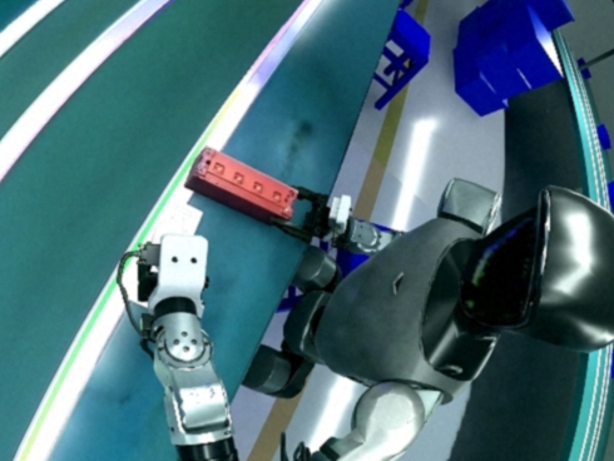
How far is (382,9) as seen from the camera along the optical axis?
41.38 inches

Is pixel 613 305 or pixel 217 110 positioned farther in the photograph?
pixel 217 110

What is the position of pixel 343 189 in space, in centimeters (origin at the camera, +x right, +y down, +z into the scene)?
(18.0, -19.6, 177.9)

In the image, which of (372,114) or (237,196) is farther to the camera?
(372,114)

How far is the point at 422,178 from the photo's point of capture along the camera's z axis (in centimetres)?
215.6

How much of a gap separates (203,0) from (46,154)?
1.587 feet

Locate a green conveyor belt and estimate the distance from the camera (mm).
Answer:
(125,160), 539 mm

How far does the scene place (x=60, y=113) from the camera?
485 mm

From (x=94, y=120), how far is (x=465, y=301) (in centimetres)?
58.4

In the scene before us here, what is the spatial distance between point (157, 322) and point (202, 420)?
0.370ft

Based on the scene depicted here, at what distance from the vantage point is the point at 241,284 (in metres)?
0.613

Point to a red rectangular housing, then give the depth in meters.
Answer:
(224, 179), 0.559 meters

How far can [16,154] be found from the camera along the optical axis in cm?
43.6

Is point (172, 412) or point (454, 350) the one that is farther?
point (454, 350)

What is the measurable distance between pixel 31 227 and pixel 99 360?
22.3 cm

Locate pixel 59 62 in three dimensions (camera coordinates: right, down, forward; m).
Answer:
(-0.427, -0.287, 0.489)

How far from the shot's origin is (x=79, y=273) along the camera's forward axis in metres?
0.471

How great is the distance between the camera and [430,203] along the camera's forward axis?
214.8cm

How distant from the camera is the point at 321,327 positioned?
57.3 cm
